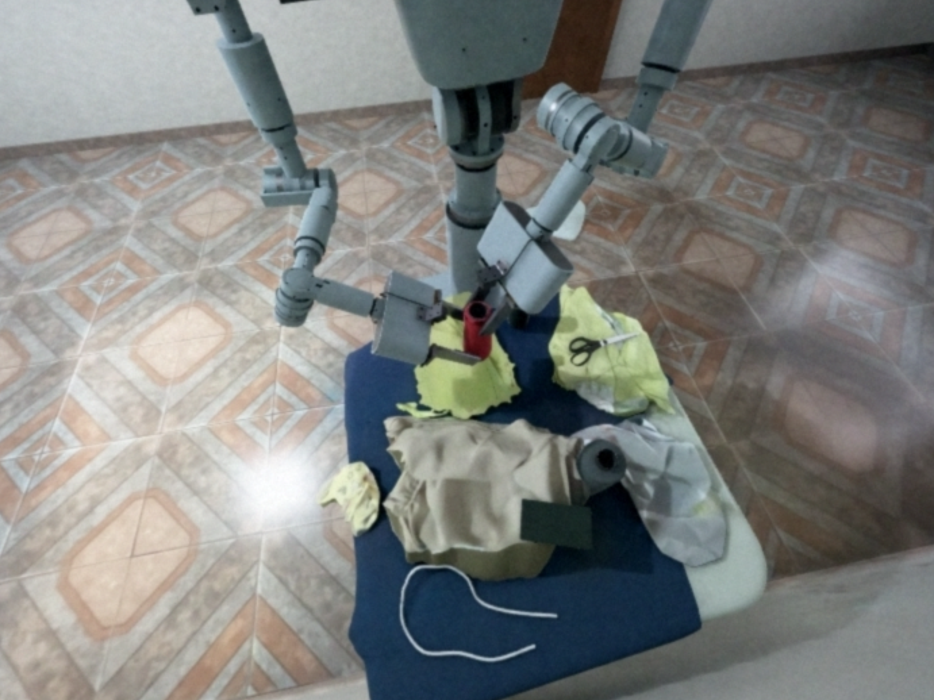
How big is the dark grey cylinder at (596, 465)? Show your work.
Real span ≈ 7.9 cm
Edges: (580, 474), (622, 453)
Span in the image = √((622 − 580)² + (474 − 453)²) = 47 px
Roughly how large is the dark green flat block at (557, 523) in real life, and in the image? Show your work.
Real span ≈ 11.5 cm
Edges: (520, 519), (591, 528)
Span in the image = √((591 − 520)² + (528 − 519)²) = 72 px
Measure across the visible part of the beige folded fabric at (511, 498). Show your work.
Real span ≈ 34.8 cm
Edges: (386, 497), (586, 500)
Span in the image = √((586 − 386)² + (500 − 497)²) = 200 px
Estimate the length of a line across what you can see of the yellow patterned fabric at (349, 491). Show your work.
Real span ≈ 12.0 cm
Edges: (332, 476), (376, 515)
Span in the image = √((376 − 332)² + (515 − 476)²) = 59 px
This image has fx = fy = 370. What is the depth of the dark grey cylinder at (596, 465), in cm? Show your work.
Depth = focal length × real span ÷ span in the image = 370 × 7.9 ÷ 47 = 62.2 cm
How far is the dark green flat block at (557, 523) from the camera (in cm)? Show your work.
Depth = focal length × real span ÷ span in the image = 370 × 11.5 ÷ 72 = 59.1 cm
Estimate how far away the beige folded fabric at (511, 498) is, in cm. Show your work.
Depth = focal length × real span ÷ span in the image = 370 × 34.8 ÷ 200 = 64.4 cm
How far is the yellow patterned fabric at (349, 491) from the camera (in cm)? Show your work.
Depth = focal length × real span ÷ span in the image = 370 × 12.0 ÷ 59 = 75.3 cm
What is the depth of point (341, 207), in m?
2.254
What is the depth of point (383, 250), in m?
2.069
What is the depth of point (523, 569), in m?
0.635
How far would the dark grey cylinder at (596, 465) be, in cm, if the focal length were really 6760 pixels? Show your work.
Depth = focal length × real span ÷ span in the image = 6760 × 7.9 ÷ 47 = 1136.3 cm
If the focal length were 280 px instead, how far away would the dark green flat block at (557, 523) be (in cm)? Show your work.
Depth = focal length × real span ÷ span in the image = 280 × 11.5 ÷ 72 = 44.7 cm
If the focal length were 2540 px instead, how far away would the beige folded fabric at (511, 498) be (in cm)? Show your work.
Depth = focal length × real span ÷ span in the image = 2540 × 34.8 ÷ 200 = 442.0 cm
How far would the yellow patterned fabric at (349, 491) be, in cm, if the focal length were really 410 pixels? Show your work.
Depth = focal length × real span ÷ span in the image = 410 × 12.0 ÷ 59 = 83.4 cm
